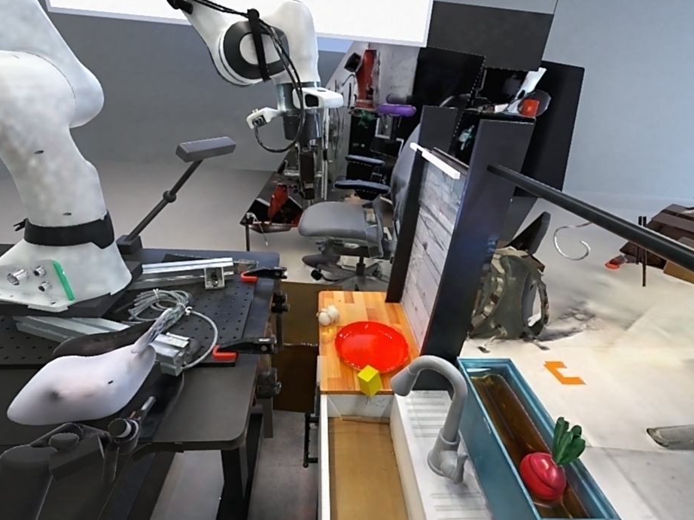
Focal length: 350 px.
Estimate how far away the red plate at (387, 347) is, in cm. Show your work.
True span: about 18.3 cm
Edge pixels: (334, 342), (408, 351)
Apparent span = sqrt((408 - 334)^2 + (351 - 342)^2) = 75 px
Distance = focal length * true span / apparent span = 350 * 18.3 / 75 = 85.4 cm
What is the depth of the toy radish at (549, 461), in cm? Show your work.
True span: about 10.4 cm
Edge pixels: (533, 493), (569, 423)
Apparent span = sqrt((569 - 533)^2 + (493 - 423)^2) = 79 px
Distance = focal length * true span / apparent span = 350 * 10.4 / 79 = 46.1 cm
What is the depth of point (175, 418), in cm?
51.3
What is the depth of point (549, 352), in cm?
183.0
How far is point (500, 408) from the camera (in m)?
0.57
